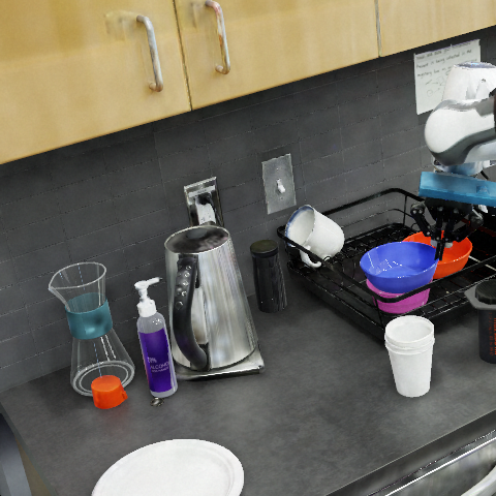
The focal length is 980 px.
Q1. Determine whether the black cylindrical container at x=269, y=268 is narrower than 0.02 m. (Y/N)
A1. N

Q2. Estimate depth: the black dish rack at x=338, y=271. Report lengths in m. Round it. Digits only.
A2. 1.8

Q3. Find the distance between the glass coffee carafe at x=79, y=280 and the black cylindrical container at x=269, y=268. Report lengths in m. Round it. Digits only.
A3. 0.4

